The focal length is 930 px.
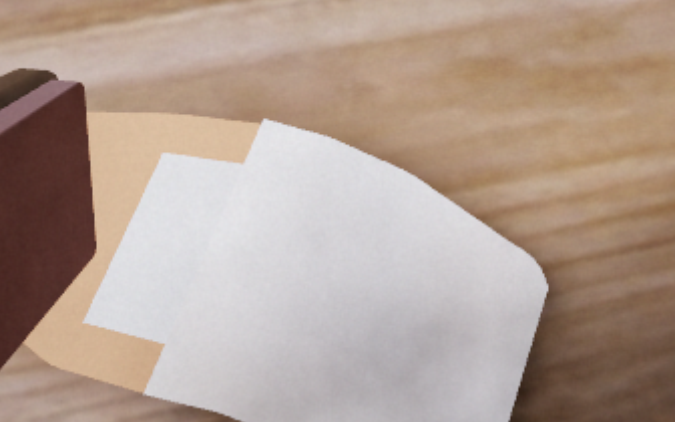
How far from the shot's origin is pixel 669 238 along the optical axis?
165 millimetres

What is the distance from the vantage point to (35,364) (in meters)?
0.16

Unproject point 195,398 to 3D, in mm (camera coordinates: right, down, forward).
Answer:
(-23, 30, 153)

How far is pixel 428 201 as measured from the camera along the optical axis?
0.16 meters

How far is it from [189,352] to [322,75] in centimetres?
5.8

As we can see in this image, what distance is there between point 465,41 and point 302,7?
0.03m

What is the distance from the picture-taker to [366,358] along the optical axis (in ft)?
0.51

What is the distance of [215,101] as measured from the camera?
0.579ft

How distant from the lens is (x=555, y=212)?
0.548ft

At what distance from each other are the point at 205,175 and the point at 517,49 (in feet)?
0.21

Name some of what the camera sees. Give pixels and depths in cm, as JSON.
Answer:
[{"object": "bandage", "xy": [244, 302], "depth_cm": 15.8}]

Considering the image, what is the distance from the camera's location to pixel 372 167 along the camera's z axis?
16.6cm

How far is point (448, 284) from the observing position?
0.519 feet

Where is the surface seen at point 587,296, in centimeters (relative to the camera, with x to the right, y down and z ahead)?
(4.4, 1.5, 16.1)
